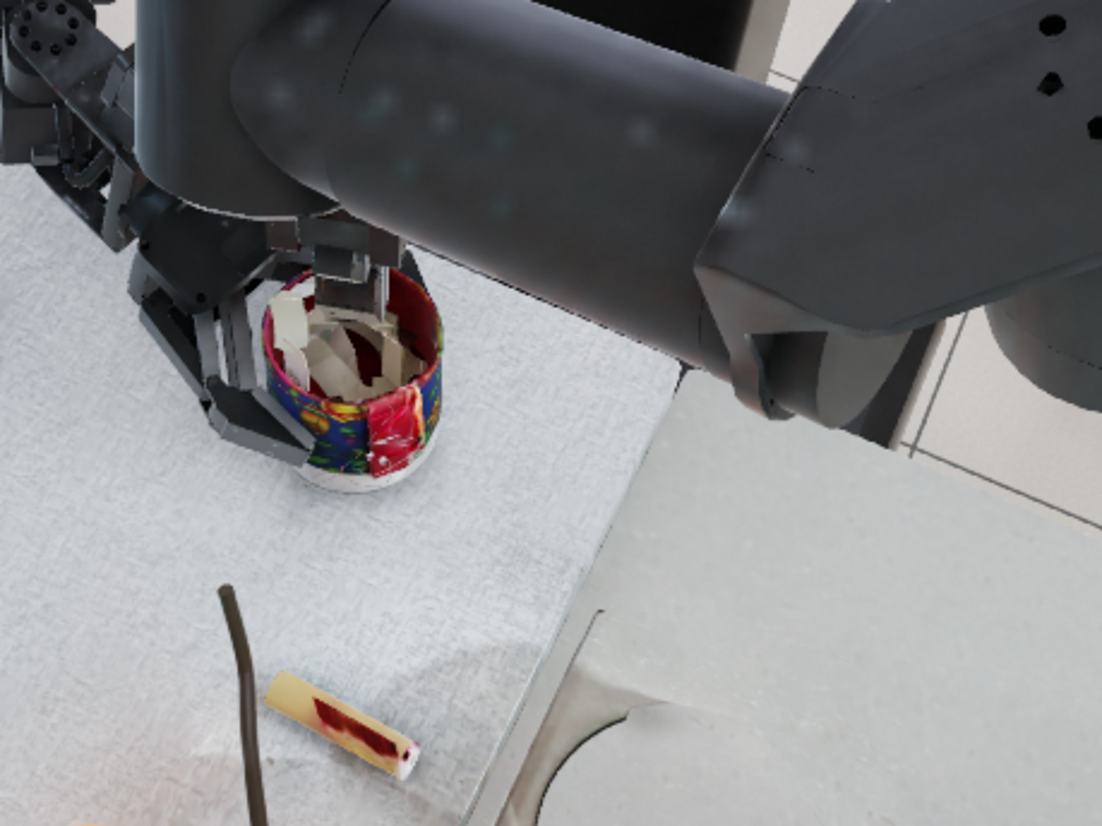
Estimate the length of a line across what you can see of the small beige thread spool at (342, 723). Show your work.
True span ≈ 7.3 cm
Opposite edges: (271, 684), (414, 764)
Span in pixels = √((414 - 271)² + (764 - 684)²) = 164 px
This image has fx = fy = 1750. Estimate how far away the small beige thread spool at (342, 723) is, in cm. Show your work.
Depth = focal length · true span / span in pixels = 1750 · 7.3 / 164 = 77.9 cm
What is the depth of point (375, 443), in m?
0.79
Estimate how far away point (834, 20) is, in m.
2.05
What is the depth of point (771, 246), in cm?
37.2
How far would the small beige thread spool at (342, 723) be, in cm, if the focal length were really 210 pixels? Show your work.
Depth = focal length · true span / span in pixels = 210 · 7.3 / 164 = 9.3 cm
